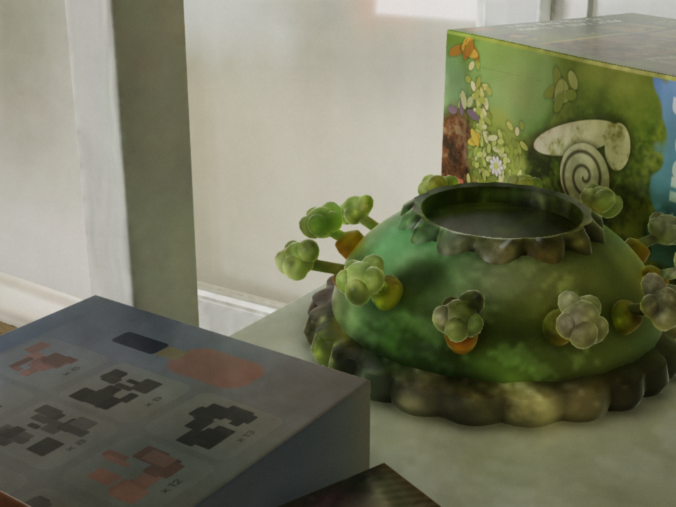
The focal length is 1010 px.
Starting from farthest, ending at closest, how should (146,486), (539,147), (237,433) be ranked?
(539,147) → (237,433) → (146,486)

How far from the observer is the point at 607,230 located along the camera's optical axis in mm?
512

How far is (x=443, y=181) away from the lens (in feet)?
1.925

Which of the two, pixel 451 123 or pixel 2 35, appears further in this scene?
pixel 2 35

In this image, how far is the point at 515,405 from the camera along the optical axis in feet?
1.450

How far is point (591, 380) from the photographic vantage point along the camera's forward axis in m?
0.451

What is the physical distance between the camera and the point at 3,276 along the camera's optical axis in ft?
4.859

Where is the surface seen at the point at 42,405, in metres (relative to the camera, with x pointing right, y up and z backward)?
(-0.098, -0.050, -0.336)

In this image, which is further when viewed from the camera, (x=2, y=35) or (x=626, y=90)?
(x=2, y=35)

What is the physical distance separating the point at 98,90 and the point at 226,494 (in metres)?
0.215

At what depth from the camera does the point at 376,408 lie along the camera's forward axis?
46.0 cm

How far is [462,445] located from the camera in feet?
1.412

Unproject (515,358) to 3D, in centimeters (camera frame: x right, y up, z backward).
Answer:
(7.8, -4.6, -44.7)

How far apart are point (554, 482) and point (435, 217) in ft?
0.548

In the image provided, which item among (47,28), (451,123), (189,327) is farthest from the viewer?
(47,28)

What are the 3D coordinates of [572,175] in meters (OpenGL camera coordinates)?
(0.143, 0.048, -0.618)

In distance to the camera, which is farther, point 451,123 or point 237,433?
point 451,123

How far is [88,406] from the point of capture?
13.22 inches

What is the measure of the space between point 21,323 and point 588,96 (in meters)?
1.092

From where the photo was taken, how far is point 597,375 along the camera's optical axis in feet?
1.493

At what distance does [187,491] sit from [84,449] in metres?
0.042

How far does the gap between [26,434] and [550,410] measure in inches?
8.98

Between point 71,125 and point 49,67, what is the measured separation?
0.079 meters
